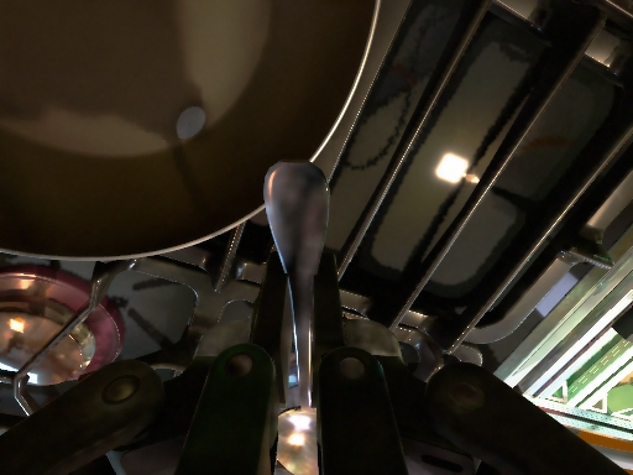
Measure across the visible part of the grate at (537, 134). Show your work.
Actual size ≈ 20.8 cm
Edges: (434, 342), (601, 8)
Size in pixels = √((601 − 434)² + (342 − 8)²) = 373 px
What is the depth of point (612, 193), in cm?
22.9
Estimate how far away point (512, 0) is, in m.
0.17
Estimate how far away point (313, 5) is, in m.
0.14
